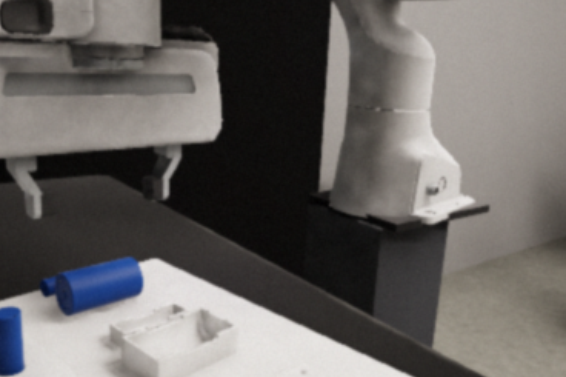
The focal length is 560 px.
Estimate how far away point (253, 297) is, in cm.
48.7
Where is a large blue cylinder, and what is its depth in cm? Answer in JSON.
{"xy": [71, 285], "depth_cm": 41.1}
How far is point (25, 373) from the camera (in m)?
0.324
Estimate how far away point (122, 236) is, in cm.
62.6
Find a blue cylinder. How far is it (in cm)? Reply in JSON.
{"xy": [9, 337], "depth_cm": 31.6}
